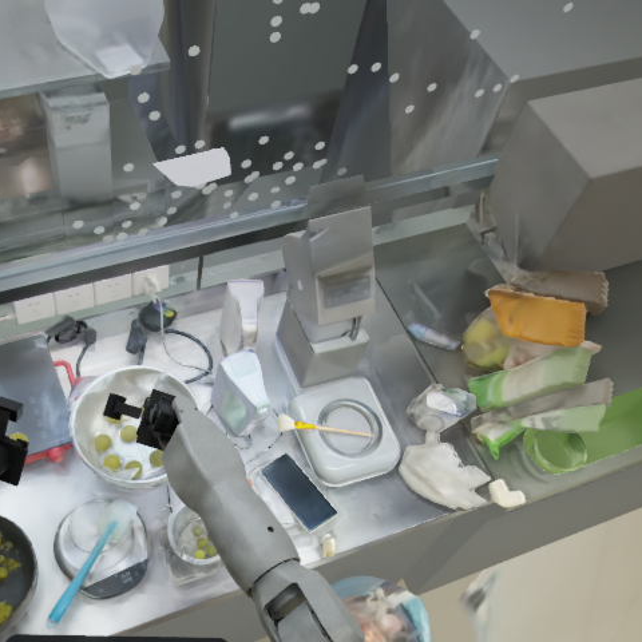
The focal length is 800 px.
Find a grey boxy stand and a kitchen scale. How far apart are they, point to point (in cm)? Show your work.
Grey boxy stand: pixel (314, 302), depth ≈ 158.7 cm
Kitchen scale: pixel (106, 571), depth ≈ 152.5 cm
Offset in the image plane ≈ 65.2 cm
Depth offset = 158.7 − 152.5 = 6.2 cm
Total distance = √(offset in the image plane² + depth offset²) = √(65.2² + 6.2²) = 65.5 cm
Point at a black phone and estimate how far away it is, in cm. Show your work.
Location: (305, 495)
Opposite edges: (272, 461), (323, 524)
Size in pixels = √((323 − 272)² + (524 − 461)²) = 81 px
Physical size ≈ 16.3 cm
Depth = focal length × physical size / size in pixels = 800 × 16.3 / 81 = 161.0 cm
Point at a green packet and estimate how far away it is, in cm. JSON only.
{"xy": [583, 424], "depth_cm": 176.6}
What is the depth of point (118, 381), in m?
1.626
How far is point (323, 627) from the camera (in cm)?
108.7
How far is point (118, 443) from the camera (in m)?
1.632
